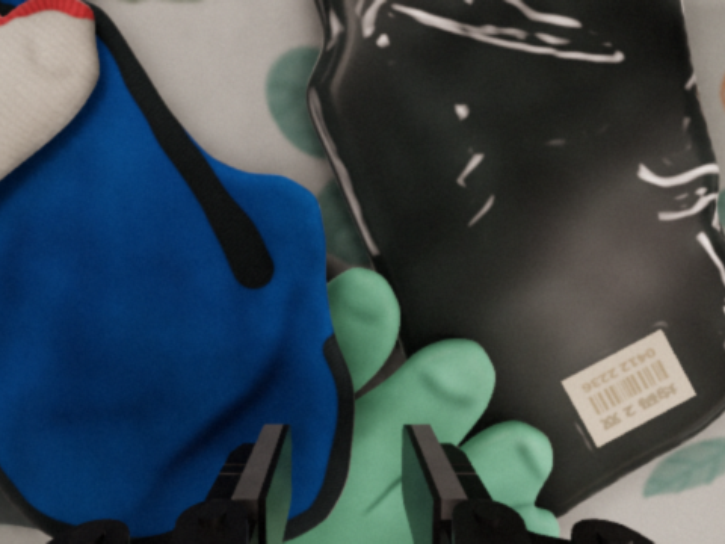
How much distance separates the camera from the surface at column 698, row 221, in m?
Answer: 0.15
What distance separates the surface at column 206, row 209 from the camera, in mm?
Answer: 139
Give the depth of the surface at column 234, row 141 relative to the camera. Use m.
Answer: 0.14
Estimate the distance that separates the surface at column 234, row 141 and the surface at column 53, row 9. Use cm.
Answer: 6
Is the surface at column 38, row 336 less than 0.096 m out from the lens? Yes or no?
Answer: No.
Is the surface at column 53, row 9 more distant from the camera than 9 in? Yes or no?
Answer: No.
